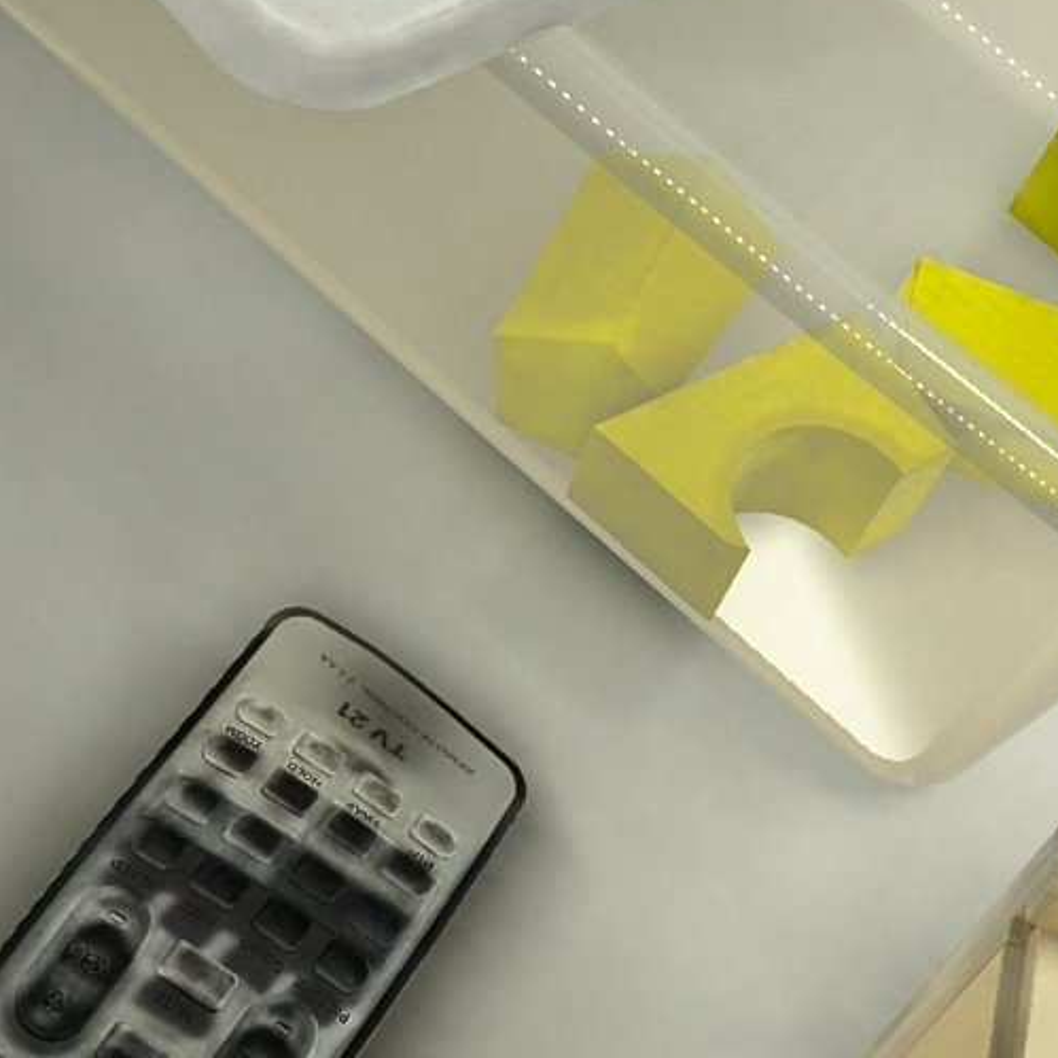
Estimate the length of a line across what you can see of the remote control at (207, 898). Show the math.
Actual size ≈ 5.0 cm
Endpoints: (104, 818), (376, 1030)
Size in the image = √((376 - 104)² + (1030 - 818)²) = 345 px
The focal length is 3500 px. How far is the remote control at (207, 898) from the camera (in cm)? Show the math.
Depth = focal length × actual size / size in the image = 3500 × 5.0 / 345 = 50.7 cm
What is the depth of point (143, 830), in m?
0.508
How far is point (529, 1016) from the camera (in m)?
0.539
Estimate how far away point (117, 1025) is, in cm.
49.0
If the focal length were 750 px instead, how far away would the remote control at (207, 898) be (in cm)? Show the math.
Depth = focal length × actual size / size in the image = 750 × 5.0 / 345 = 10.9 cm
